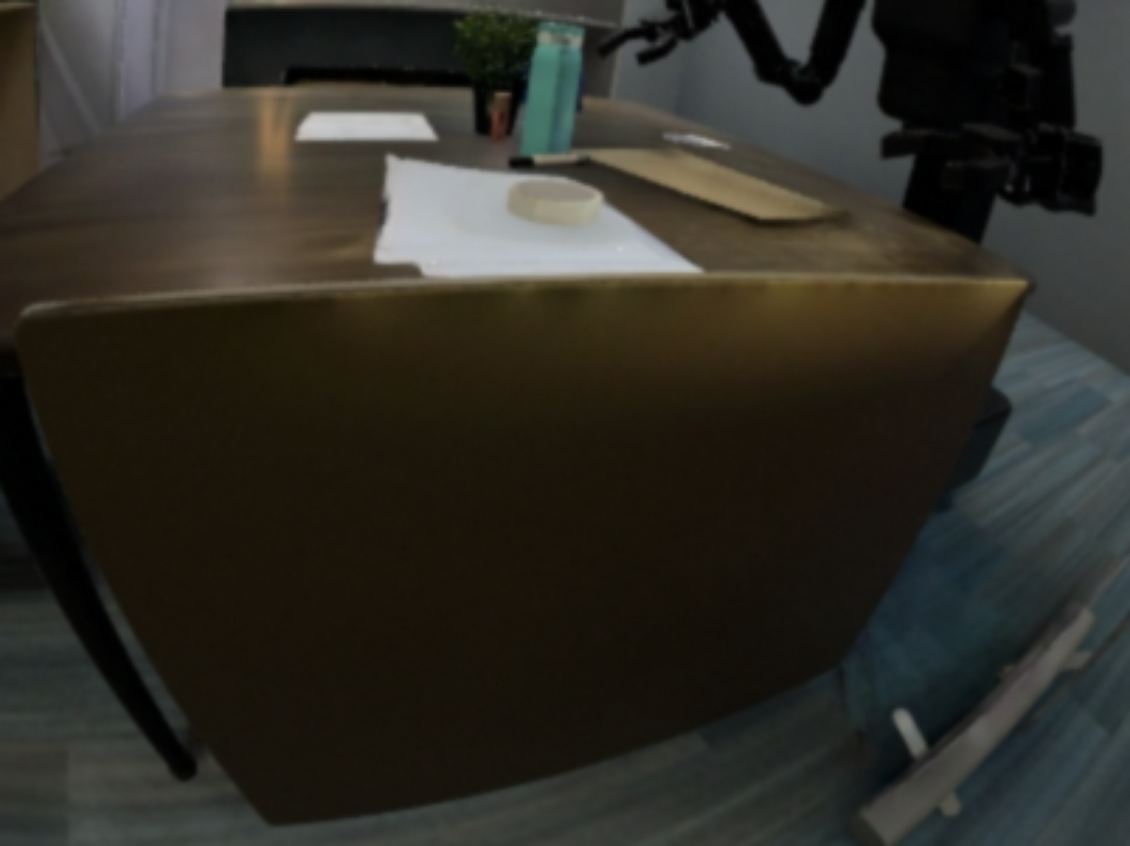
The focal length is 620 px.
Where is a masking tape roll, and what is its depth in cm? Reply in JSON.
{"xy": [583, 209], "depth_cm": 57.7}
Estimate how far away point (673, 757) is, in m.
0.81
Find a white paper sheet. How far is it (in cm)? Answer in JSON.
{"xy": [378, 133], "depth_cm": 90.4}
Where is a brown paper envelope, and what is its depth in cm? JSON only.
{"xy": [723, 181], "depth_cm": 91.1}
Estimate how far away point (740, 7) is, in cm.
112.8
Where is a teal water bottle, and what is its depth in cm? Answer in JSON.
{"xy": [555, 63], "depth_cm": 77.7}
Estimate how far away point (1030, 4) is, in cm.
73.5
